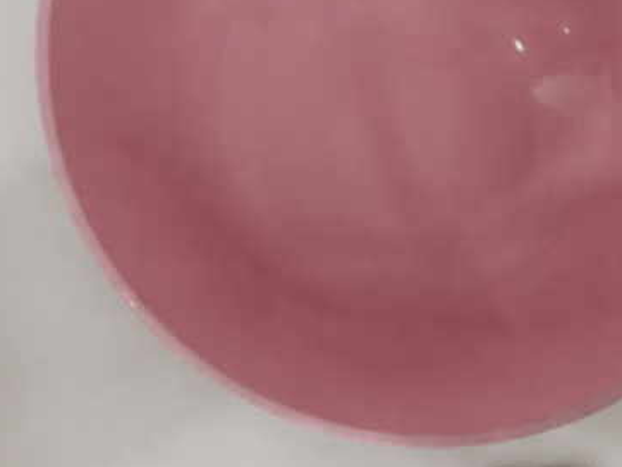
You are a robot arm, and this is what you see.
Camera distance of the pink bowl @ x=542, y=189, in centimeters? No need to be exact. In camera coordinates, the pink bowl @ x=542, y=189 has a depth of 24 centimeters.
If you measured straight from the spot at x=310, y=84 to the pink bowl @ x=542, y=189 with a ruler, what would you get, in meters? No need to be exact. In the real scene, the spot at x=310, y=84 and the pink bowl @ x=542, y=189 are separated by 0.07 meters, point to point.
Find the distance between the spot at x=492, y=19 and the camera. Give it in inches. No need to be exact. The distance between the lens and the spot at x=492, y=19 is 10 inches.
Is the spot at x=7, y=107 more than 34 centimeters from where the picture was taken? No
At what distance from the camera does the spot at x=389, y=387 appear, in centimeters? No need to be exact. The range from the camera to the spot at x=389, y=387 is 20 centimeters.
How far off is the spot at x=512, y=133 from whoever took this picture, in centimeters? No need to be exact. The estimated depth of the spot at x=512, y=133 from the camera is 24 centimeters.
